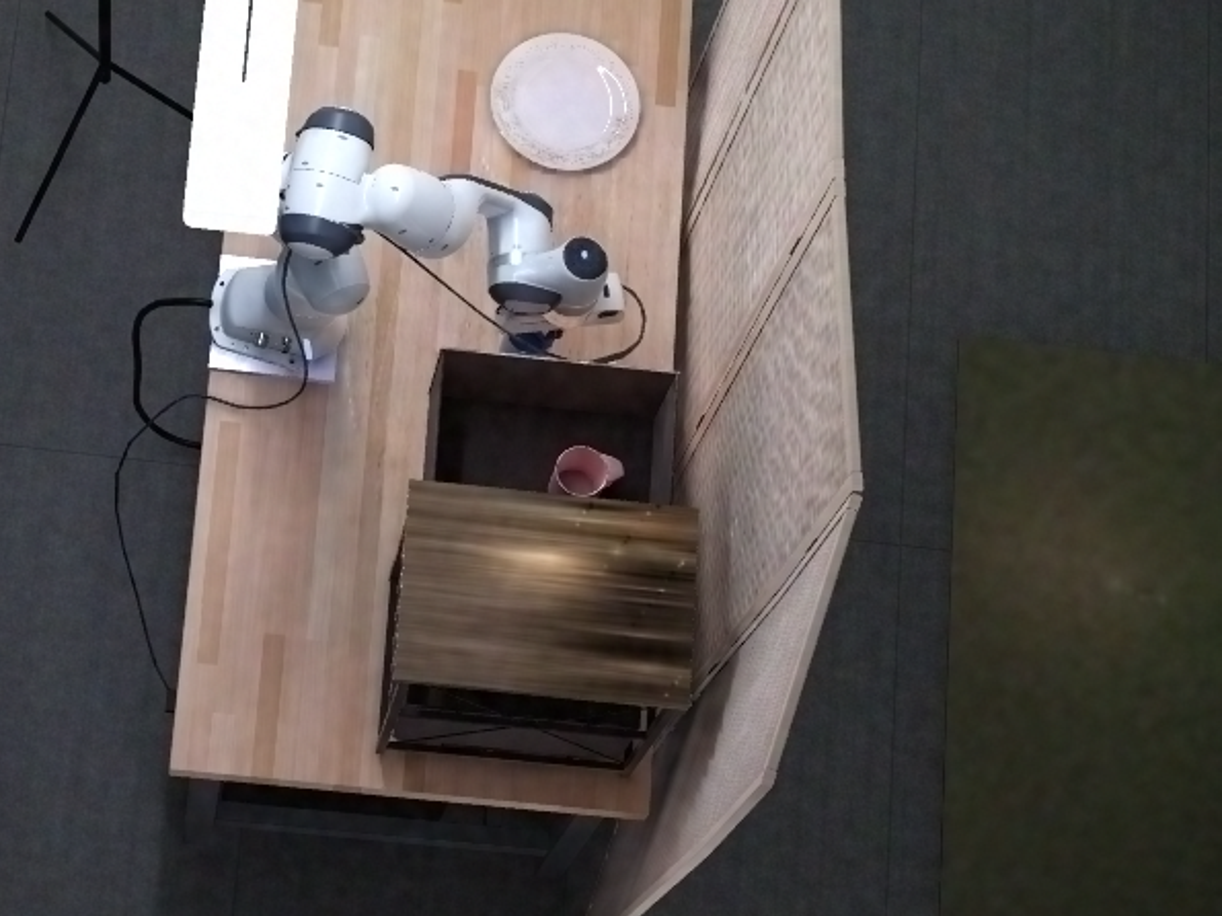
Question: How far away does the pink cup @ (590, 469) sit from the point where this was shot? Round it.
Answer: ~4.6m.

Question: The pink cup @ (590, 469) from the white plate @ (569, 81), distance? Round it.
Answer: ~0.8m.

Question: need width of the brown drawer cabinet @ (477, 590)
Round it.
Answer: ~0.4m.

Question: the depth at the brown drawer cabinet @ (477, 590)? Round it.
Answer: ~4.4m.

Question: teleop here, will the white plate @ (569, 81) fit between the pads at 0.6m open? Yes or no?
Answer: Yes.

